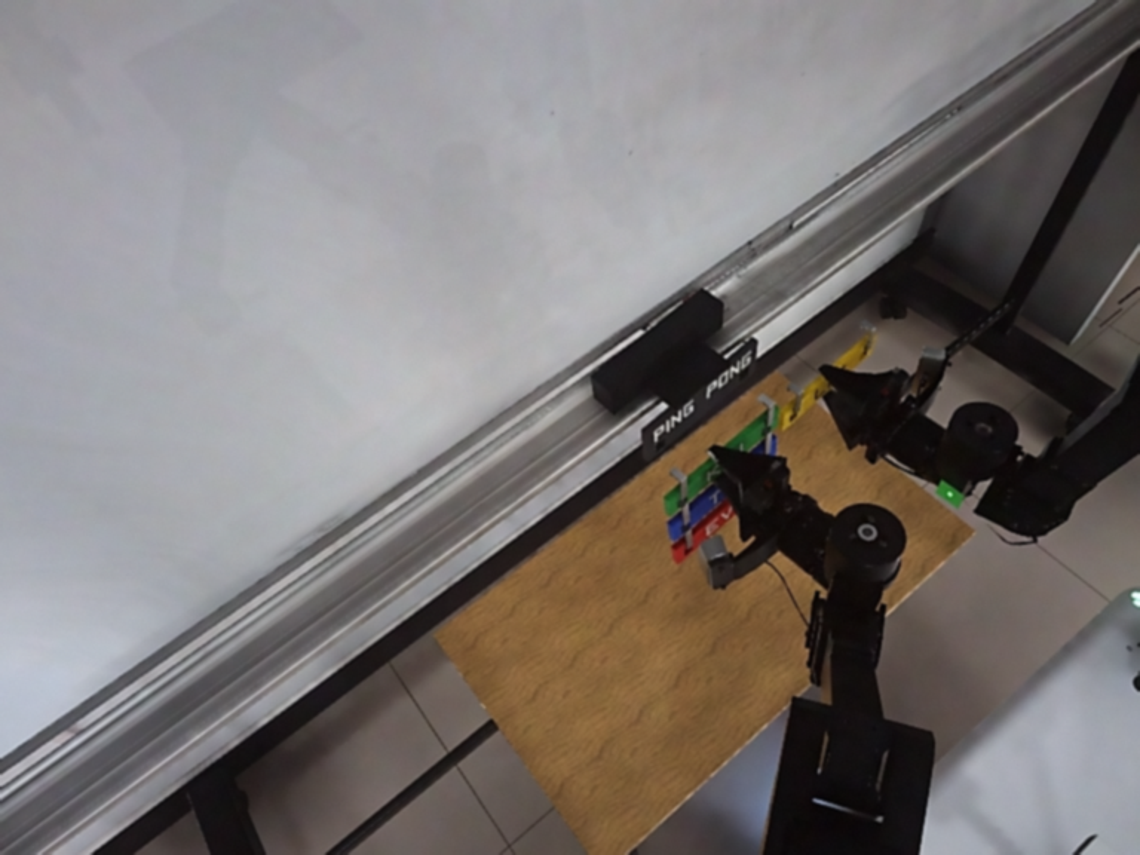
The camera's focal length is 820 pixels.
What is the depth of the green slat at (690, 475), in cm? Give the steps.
Real size ≈ 6.7 cm
Edge pixels: (663, 499), (711, 458)
Size in the image = √((711 − 663)² + (499 − 458)²) = 63 px
Depth = focal length × real size ÷ size in the image = 820 × 6.7 ÷ 63 = 87.2 cm
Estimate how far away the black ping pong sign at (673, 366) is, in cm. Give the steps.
Real size ≈ 10.7 cm
Edge pixels: (645, 332), (709, 410)
Size in the image = √((709 − 645)² + (410 − 332)²) = 101 px
Depth = focal length × real size ÷ size in the image = 820 × 10.7 ÷ 101 = 86.9 cm
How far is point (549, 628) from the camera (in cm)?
107.6
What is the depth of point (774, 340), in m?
1.935
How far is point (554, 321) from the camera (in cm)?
75.1
